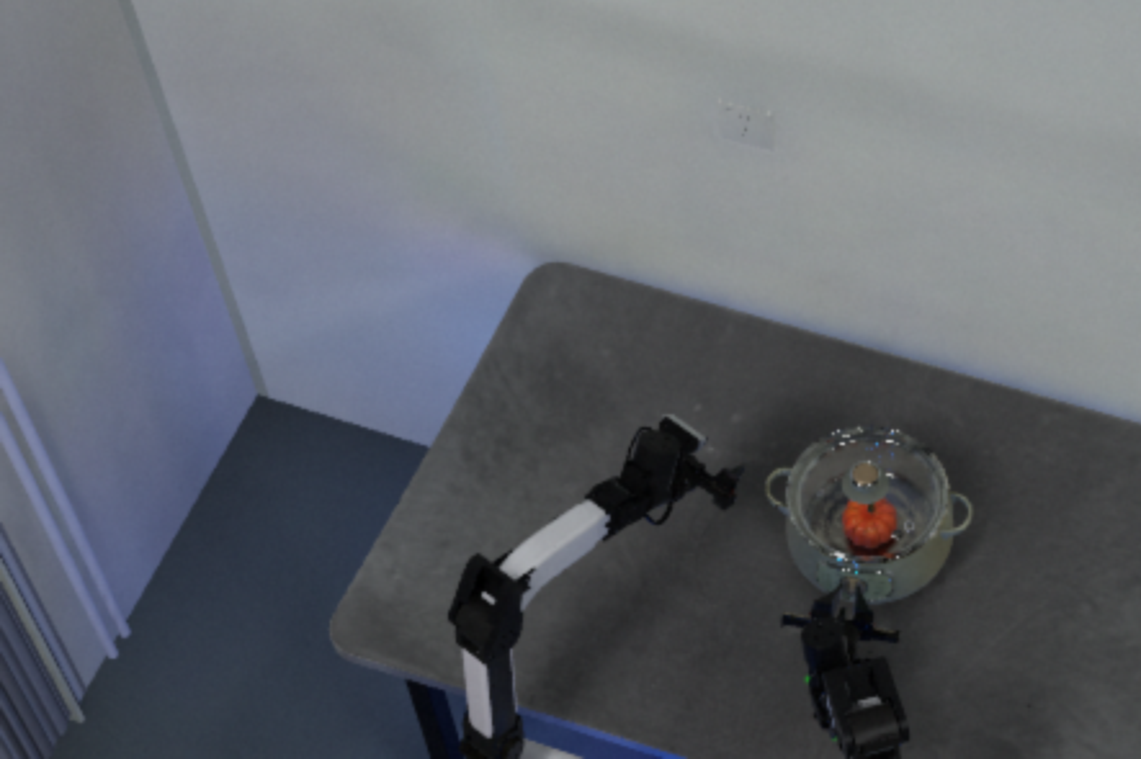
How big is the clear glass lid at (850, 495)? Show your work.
Real size ≈ 23.6 cm
Edge pixels: (786, 495), (947, 495)
Size in the image = 947 - 786 = 161 px
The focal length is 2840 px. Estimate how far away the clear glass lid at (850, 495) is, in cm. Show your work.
Depth = focal length · real size / size in the image = 2840 · 23.6 / 161 = 416.3 cm
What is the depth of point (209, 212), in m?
4.996
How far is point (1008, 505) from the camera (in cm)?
430.8
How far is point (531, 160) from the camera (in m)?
4.471
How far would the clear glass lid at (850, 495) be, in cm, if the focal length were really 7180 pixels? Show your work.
Depth = focal length · real size / size in the image = 7180 · 23.6 / 161 = 1052.5 cm
